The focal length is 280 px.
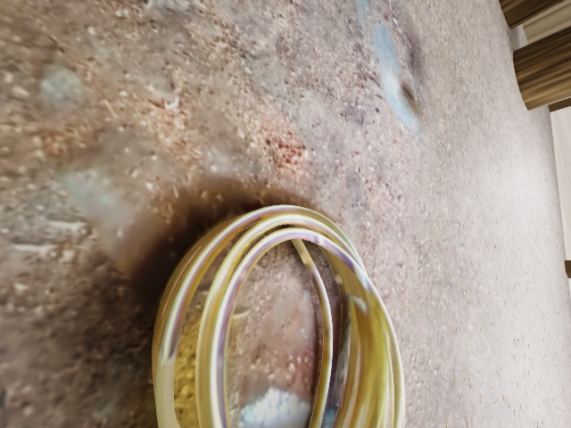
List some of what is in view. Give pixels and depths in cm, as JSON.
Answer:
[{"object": "yellow coiled hose", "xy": [371, 397], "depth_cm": 38.6}]

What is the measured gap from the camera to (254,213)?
0.295m

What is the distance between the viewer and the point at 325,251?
0.424 meters

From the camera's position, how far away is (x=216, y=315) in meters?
0.233

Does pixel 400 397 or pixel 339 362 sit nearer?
pixel 400 397

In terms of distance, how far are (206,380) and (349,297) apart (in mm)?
271

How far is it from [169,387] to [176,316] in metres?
0.051

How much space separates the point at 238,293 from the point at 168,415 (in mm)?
101

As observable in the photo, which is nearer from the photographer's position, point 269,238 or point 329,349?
point 269,238

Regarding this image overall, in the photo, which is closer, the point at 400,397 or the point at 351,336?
the point at 400,397

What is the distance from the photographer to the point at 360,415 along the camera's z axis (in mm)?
380

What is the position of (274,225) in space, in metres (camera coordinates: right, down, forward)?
(-0.012, 0.013, 0.303)

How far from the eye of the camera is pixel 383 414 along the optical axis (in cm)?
36.3

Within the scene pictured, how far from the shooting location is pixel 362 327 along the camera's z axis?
1.402ft

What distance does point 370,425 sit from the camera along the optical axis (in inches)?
14.38

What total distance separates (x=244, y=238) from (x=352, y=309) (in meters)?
0.250

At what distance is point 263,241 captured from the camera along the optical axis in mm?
280

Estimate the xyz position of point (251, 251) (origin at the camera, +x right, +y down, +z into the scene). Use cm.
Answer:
(-3.4, 3.7, 26.8)
